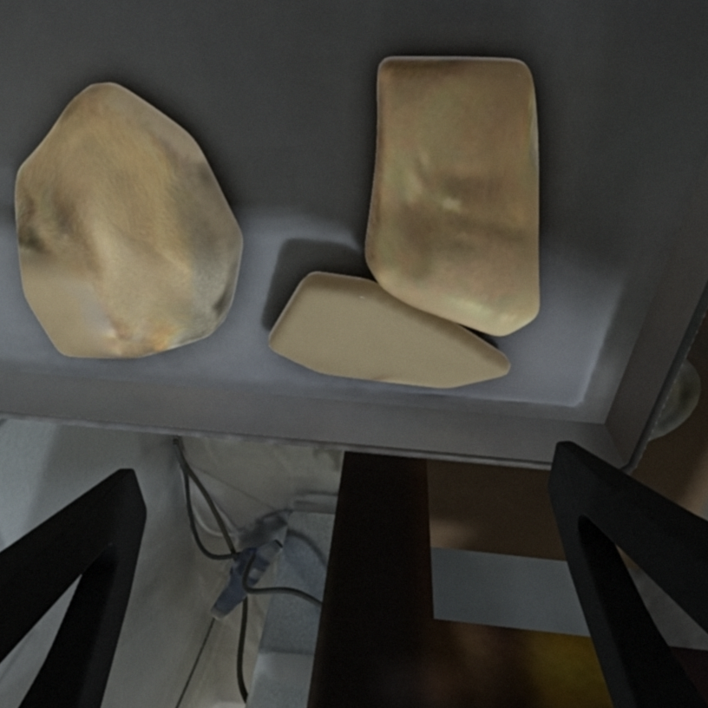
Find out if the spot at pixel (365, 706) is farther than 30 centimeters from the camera no
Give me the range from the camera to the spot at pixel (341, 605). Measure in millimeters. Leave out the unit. 193
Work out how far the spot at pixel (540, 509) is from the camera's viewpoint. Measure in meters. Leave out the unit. 0.747
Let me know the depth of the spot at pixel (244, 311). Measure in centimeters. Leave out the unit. 18.2
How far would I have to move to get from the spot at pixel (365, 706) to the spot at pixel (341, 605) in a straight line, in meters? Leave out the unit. 0.033
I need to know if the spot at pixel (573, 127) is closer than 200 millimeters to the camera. yes
